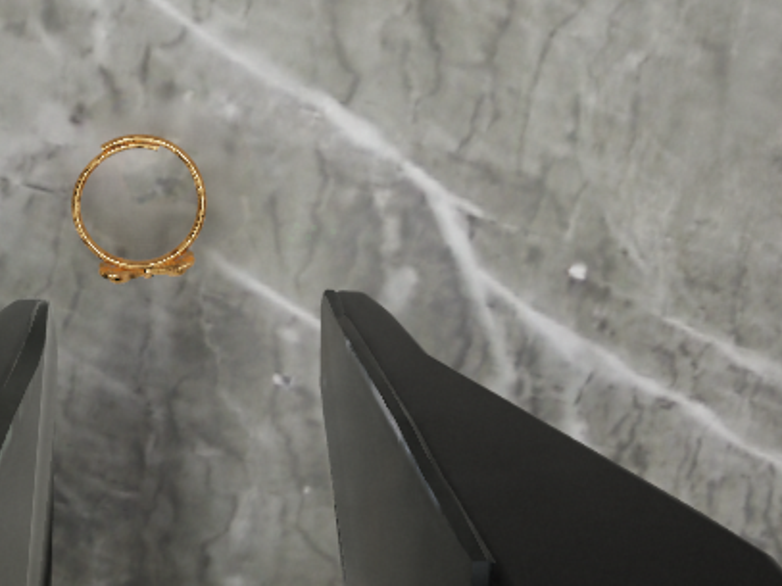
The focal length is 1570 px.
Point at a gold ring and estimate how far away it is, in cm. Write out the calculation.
Position in the image: (123, 269)
Endpoints: (129, 134), (148, 278)
Span in pixels = √((148 - 129)² + (278 - 134)²) = 145 px
Physical span ≈ 2.3 cm
Depth = focal length × physical span / span in pixels = 1570 × 2.3 / 145 = 24.9 cm
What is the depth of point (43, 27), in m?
0.240
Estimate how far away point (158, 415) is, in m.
0.258
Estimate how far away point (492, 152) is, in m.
0.248
